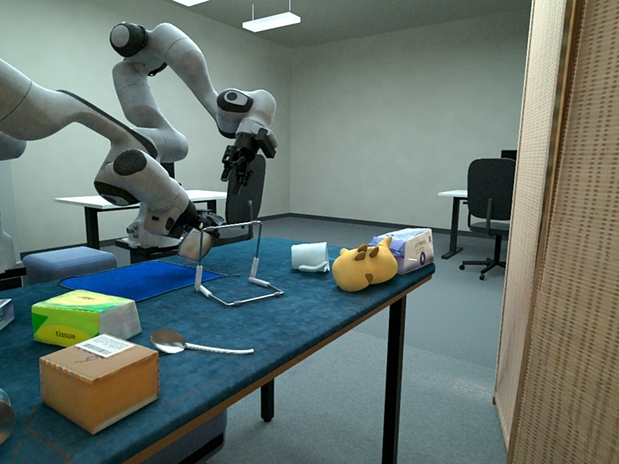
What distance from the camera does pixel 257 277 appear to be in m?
1.101

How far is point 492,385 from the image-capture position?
6.633ft

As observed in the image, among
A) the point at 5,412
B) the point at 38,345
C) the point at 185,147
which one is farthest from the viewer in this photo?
the point at 185,147

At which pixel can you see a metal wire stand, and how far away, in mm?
(199,271), 950 mm

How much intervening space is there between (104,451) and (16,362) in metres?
0.289

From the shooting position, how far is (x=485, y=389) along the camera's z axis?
77.85 inches

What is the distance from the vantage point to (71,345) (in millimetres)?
666

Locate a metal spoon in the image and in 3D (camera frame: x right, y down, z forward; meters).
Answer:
(165,336), at (-0.233, 0.169, 0.675)

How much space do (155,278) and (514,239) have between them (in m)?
1.356

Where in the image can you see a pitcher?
[301,260]

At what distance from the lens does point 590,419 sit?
112.7 centimetres

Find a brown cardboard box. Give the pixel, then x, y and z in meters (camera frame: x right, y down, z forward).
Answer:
(105, 376), at (-0.231, 0.164, 0.470)

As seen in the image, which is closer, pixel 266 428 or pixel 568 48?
pixel 568 48

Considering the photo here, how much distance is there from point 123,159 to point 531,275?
123.5 cm

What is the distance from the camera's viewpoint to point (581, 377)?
1.149 m

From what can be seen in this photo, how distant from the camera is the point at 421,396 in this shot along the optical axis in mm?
1917

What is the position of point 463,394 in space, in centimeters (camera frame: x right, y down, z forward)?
(72.0, 75.7, 193.8)

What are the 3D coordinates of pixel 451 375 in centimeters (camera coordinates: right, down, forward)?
(72.2, 72.8, 210.8)

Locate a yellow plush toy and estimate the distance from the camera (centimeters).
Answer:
[364,258], 98.6 centimeters

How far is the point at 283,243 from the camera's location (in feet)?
5.079

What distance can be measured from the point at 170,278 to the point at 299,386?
114.0 cm

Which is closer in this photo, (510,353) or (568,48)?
(568,48)
